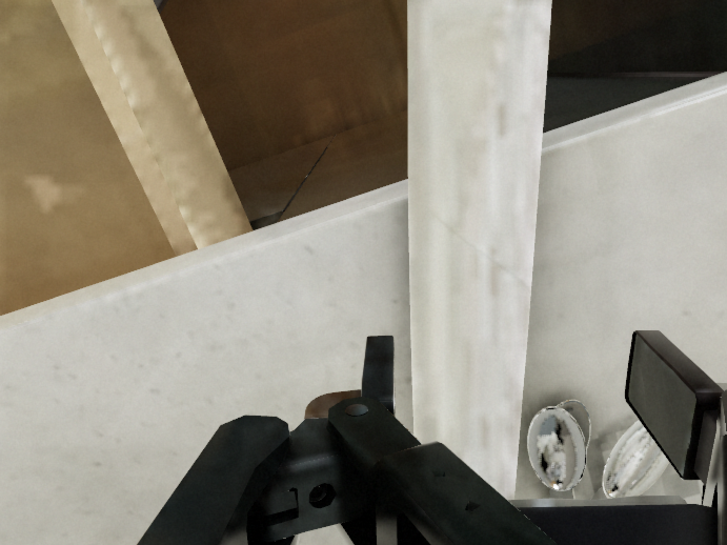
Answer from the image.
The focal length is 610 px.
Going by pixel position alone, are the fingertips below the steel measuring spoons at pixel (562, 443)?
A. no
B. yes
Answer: A
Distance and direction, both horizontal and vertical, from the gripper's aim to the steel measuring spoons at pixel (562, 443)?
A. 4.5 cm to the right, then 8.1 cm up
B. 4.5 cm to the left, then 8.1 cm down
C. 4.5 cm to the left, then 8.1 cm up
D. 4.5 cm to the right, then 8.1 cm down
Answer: D
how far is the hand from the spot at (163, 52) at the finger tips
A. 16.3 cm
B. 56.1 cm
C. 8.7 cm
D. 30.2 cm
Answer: D
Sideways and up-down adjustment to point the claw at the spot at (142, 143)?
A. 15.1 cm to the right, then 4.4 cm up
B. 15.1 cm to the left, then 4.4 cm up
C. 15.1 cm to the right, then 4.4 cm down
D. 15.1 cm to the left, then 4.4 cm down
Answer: B
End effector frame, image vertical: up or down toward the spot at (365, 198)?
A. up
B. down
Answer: A
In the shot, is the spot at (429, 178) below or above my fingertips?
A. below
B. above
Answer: B
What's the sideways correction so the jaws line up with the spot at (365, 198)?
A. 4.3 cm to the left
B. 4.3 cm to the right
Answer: A
